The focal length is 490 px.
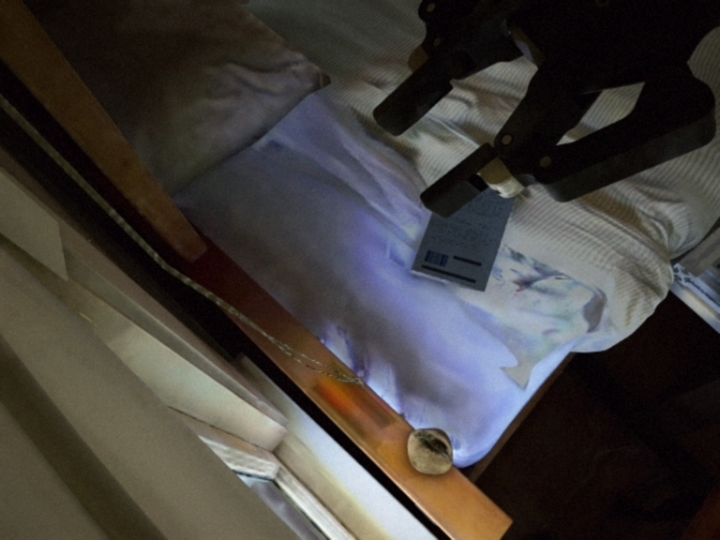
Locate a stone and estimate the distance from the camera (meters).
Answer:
(432, 452), 0.593 meters

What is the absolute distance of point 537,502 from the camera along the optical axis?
138.1cm

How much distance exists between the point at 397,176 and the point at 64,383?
81.2cm

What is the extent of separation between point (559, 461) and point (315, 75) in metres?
1.240

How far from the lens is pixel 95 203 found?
1.853 m

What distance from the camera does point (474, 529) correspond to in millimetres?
580

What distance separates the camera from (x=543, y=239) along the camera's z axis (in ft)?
2.696

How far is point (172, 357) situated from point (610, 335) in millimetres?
702

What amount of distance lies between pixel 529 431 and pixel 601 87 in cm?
144.7

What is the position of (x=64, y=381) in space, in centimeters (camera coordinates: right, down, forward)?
(-7.9, 3.0, 13.1)

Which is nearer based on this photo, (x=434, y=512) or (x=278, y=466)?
(x=434, y=512)

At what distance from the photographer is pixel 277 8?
1.185 metres

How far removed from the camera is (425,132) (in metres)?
0.928

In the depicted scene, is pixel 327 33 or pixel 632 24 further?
pixel 327 33

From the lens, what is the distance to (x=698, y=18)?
0.166m

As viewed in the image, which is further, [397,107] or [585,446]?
[585,446]

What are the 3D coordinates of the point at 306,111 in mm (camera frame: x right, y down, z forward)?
(-109, -322, 993)

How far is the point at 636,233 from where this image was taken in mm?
793
